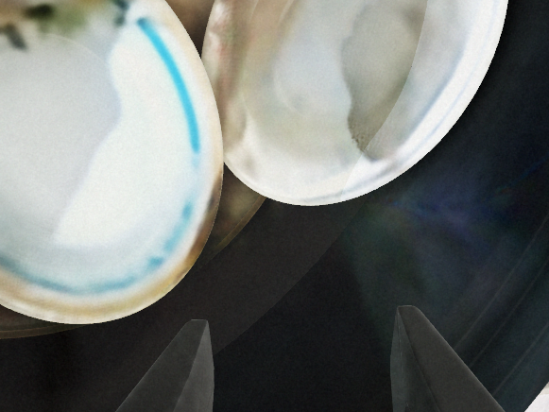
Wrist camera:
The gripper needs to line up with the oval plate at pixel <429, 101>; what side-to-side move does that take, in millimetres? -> Right by 48 mm.
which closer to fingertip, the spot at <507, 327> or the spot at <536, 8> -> The spot at <507, 327>.
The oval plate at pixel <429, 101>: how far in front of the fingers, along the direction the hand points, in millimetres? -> 154 mm.
